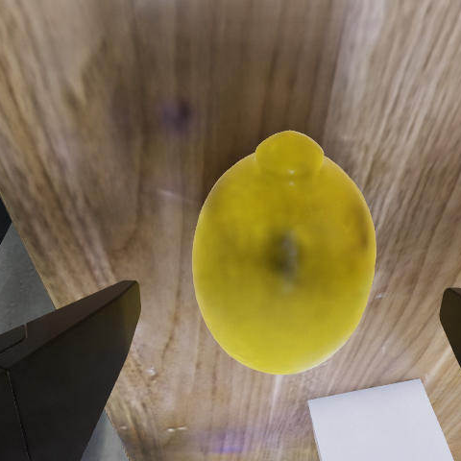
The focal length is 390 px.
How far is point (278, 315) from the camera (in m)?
0.099
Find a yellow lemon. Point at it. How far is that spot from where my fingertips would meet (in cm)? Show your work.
Where the fingertips would meet: at (289, 301), depth ≈ 11.2 cm
Yellow lemon: at (289, 286), depth ≈ 9.5 cm
Ahead = object depth − fingertip depth = 9.5 − 11.2 = -1.7 cm
Right of the fingertips ≈ -0.2 cm
Down from the fingertips ≈ -0.7 cm
Straight-line distance = √(ahead² + right² + down²) = √((-1.7)² + (-0.2)² + (-0.7)²) = 1.8 cm
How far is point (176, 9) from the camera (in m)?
0.100
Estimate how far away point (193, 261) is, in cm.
11.5
